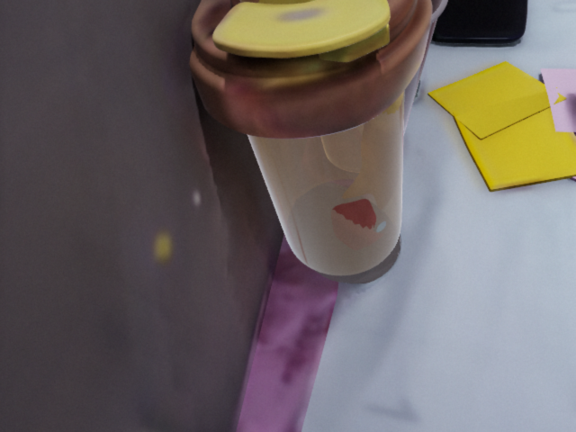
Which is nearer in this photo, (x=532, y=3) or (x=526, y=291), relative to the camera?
(x=526, y=291)

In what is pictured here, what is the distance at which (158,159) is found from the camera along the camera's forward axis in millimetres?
156

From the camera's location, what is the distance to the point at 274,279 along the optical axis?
0.301m

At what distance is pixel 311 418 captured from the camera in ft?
0.810

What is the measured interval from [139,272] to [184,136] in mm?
57

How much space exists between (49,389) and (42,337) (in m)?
0.015

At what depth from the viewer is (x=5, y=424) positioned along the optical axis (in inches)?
4.01

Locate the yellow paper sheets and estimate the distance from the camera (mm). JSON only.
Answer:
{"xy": [504, 116], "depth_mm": 333}

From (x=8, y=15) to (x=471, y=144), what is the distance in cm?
30.5

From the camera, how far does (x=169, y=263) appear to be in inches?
6.61

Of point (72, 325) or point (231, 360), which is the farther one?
point (231, 360)

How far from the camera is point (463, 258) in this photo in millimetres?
282

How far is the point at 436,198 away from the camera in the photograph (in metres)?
0.312

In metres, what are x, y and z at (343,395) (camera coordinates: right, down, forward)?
(0.032, 0.104, 0.250)

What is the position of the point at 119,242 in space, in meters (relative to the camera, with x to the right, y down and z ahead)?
(-0.054, 0.008, 0.138)

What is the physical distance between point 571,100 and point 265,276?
26.8cm

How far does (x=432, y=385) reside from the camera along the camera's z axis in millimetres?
244

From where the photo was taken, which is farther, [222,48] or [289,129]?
[289,129]
